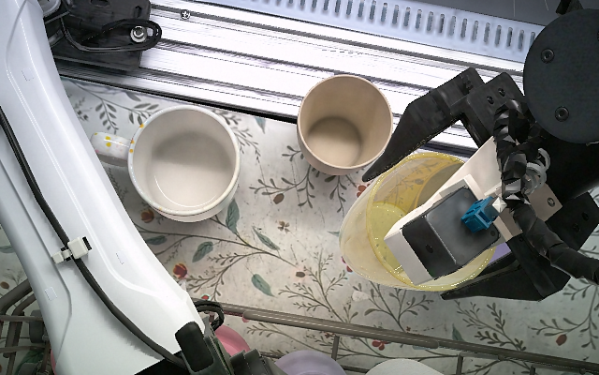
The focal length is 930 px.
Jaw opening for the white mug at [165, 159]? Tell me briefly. Maybe 9.0 centimetres.
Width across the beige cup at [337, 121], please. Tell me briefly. Looks like 7.9 centimetres.
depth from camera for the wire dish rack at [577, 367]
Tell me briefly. Estimated at 68.6 centimetres.
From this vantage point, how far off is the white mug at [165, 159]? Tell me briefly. 83.6 centimetres, roughly.
